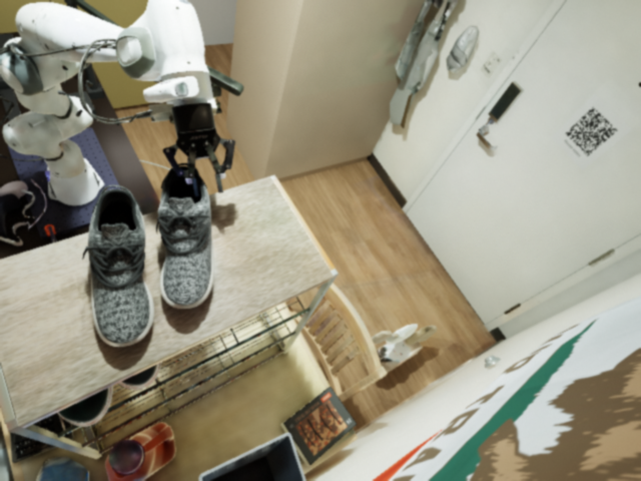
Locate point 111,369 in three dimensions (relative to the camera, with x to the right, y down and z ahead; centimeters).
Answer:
(-35.5, 21.9, 69.2)

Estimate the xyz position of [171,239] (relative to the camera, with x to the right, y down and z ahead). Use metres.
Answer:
(-0.275, -0.001, 0.753)

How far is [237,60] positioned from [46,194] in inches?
53.85

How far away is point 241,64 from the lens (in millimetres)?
2366

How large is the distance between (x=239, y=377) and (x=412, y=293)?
1.522m

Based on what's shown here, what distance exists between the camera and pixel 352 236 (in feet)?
8.881

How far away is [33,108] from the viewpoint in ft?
3.688

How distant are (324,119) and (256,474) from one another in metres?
1.856

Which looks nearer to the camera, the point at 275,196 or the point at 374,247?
the point at 275,196

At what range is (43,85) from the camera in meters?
0.967

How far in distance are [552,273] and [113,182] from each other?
2.101 metres

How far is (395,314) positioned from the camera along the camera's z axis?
248.9cm

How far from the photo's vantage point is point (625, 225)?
173.3 centimetres

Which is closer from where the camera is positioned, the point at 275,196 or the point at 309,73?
the point at 275,196

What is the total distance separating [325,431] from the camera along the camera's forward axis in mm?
1277

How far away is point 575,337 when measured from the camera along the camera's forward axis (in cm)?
53.0

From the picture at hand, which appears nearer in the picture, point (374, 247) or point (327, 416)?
point (327, 416)
